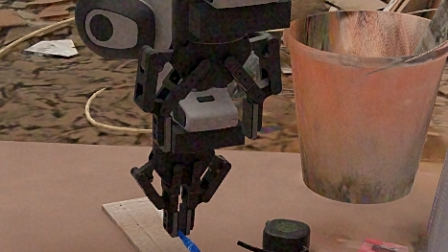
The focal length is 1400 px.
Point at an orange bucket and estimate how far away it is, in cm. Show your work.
Pixel: (352, 145)
Opposite edges: (295, 107), (434, 106)
Size in the image = √((434 − 295)² + (107 − 106)²) = 139 px
Physical size ≈ 19.0 cm
Depth = focal length × physical size / size in the image = 1400 × 19.0 / 139 = 191.4 cm
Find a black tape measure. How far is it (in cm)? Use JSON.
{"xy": [279, 244], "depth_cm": 182.4}
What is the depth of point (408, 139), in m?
1.93
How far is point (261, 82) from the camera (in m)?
1.39
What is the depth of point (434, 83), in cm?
190.9
